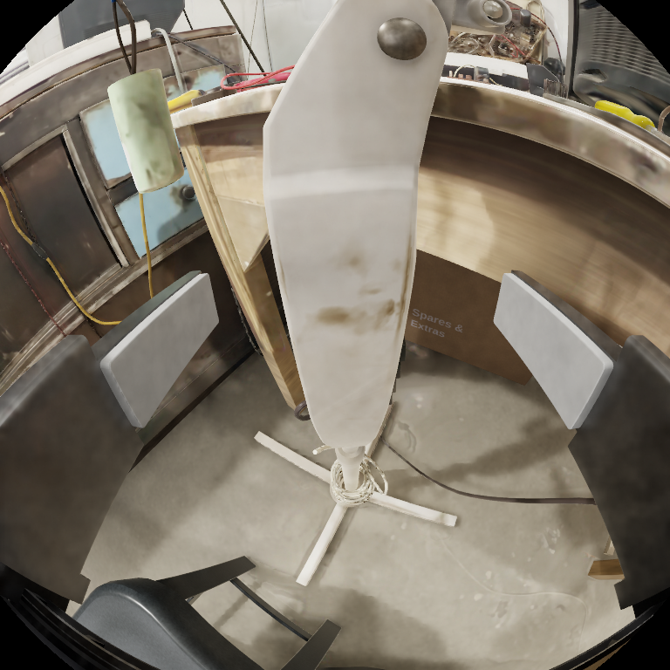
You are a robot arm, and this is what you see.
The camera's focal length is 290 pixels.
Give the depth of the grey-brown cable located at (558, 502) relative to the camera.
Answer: Seen from the camera, the grey-brown cable located at (558, 502) lies at a depth of 180 mm.
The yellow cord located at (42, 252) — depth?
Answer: The camera is separated from the yellow cord located at (42, 252) by 316 mm.
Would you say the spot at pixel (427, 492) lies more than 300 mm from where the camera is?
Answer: Yes
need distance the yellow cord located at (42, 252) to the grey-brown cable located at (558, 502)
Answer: The straight-line distance between the yellow cord located at (42, 252) and the grey-brown cable located at (558, 502) is 793 mm.
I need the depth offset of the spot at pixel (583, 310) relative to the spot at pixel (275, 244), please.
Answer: The offset in depth of the spot at pixel (583, 310) relative to the spot at pixel (275, 244) is 48 mm.
